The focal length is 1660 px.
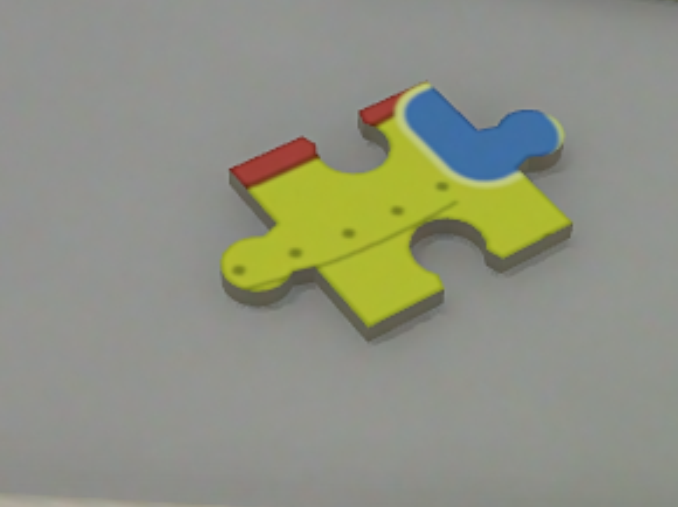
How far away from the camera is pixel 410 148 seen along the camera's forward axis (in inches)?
7.86

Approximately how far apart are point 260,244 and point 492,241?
26 mm

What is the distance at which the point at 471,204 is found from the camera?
19.4 cm

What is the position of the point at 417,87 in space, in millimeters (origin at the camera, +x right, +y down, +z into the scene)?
(10, -21, 207)

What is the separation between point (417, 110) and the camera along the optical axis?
20.4 centimetres

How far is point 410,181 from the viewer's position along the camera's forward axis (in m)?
0.196

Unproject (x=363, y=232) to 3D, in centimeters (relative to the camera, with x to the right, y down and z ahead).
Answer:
(0.3, -0.2, 19.0)

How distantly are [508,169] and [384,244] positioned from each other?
0.064 feet

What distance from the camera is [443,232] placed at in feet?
0.636

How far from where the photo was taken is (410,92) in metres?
0.206

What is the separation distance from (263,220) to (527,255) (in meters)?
0.031

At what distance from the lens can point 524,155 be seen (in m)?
0.199

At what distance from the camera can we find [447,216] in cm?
19.2

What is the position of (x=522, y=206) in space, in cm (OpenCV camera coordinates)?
(2.1, -0.5, 19.4)

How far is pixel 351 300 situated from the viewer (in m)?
0.183
